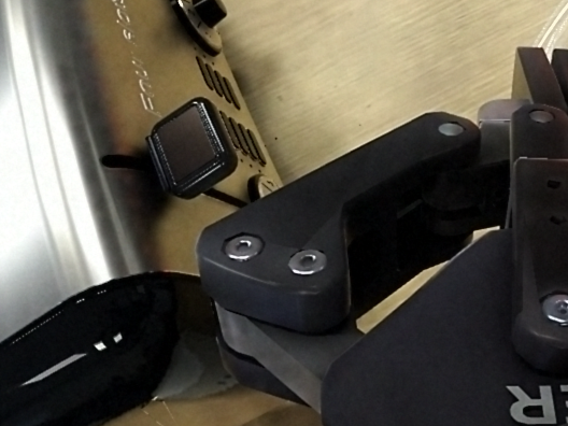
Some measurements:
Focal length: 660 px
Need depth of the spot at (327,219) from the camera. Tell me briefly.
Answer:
Roughly 9.8 centimetres.
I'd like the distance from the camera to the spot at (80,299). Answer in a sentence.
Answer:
It's 20.1 centimetres away.
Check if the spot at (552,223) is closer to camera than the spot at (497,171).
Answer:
Yes.
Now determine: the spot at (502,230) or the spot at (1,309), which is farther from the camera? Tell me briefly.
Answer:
The spot at (1,309), by depth.
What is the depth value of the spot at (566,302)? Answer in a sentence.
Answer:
The camera is 7.4 centimetres from the spot at (566,302).
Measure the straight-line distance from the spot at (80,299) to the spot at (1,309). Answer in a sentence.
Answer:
My estimate is 3.7 centimetres.
